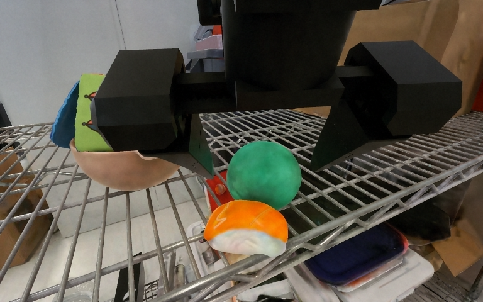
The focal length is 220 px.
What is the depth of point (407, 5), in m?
0.37
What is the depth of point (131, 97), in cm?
10.2
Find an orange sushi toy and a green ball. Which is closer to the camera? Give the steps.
Orange sushi toy: pixel (248, 224), depth: about 15.1 cm
Green ball: pixel (258, 182), depth: about 17.6 cm
Depths: 15.1 < 17.6
Closer: orange sushi toy
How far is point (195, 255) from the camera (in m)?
0.66
